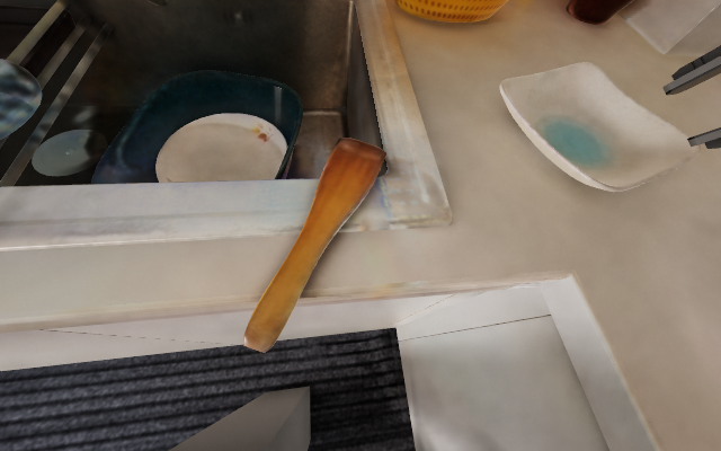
How much farther than the wooden spatula @ (319,229) is the white square dish @ (568,111) from the camera? (Unit: cm) Format: JSON
Answer: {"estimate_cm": 11.1}
How far does the camera sit from the surface at (345,379)? (Unit: cm) Format: JSON
Answer: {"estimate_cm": 84.8}
What is the direct line distance between the surface at (425,274) and the white square dish @ (568,111)? (Unit: cm) Format: JSON
Answer: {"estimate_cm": 29.3}
distance camera the surface at (423,58)
(Unit: cm) Format: JSON
Answer: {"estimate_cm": 34.1}
Between the surface at (96,386) and the surface at (425,274), which is at greater depth? Format: JSON
Answer: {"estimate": "surface at (96,386)"}
